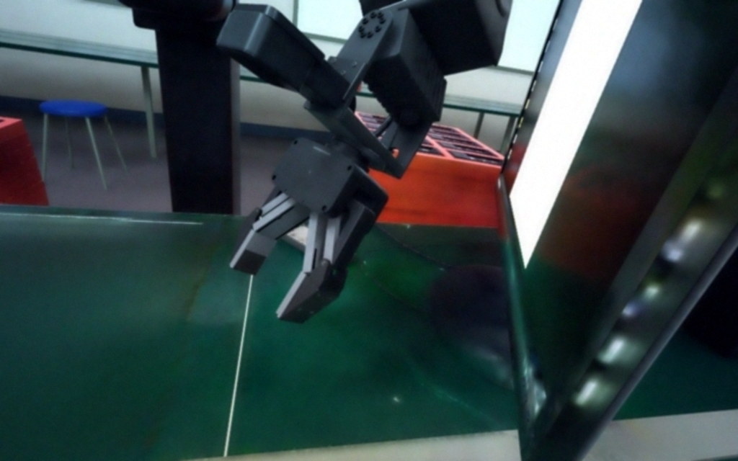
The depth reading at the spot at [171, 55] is 0.776 m.
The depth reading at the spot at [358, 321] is 0.398 m.
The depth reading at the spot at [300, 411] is 0.290 m.
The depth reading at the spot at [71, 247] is 0.442 m.
